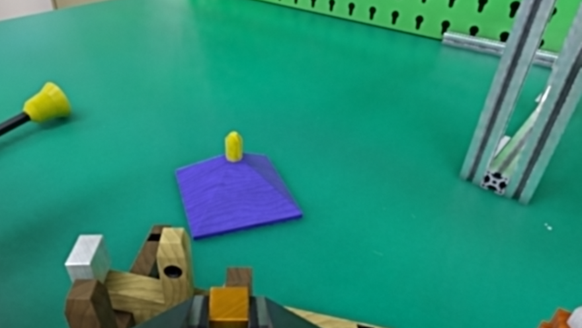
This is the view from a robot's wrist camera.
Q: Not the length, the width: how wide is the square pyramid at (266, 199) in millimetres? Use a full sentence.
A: The estimated width of the square pyramid at (266, 199) is 94 mm.
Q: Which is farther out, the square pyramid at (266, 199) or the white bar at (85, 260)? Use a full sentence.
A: Between the square pyramid at (266, 199) and the white bar at (85, 260), the one lying at greater depth is the square pyramid.
